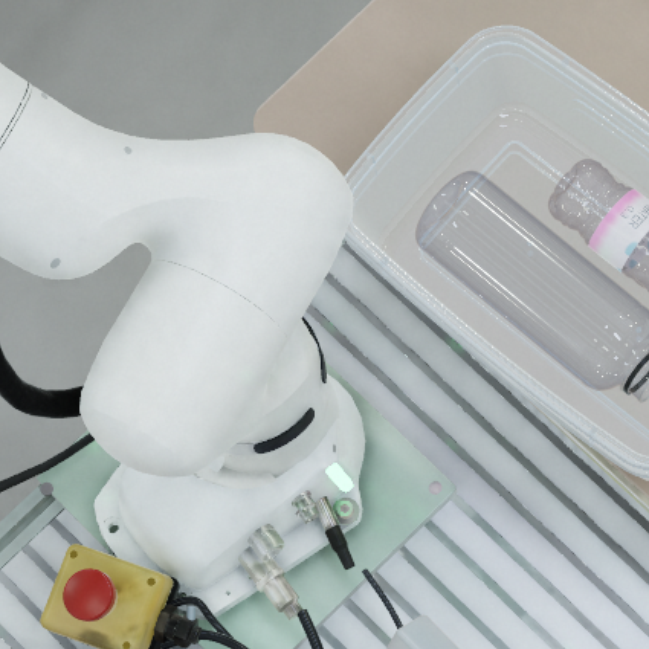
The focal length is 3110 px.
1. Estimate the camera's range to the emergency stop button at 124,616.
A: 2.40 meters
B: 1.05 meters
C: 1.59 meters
A
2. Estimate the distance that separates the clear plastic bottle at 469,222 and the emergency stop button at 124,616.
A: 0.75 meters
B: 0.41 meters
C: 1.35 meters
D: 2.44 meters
B
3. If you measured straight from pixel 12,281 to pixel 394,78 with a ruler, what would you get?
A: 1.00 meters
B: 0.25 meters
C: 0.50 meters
A
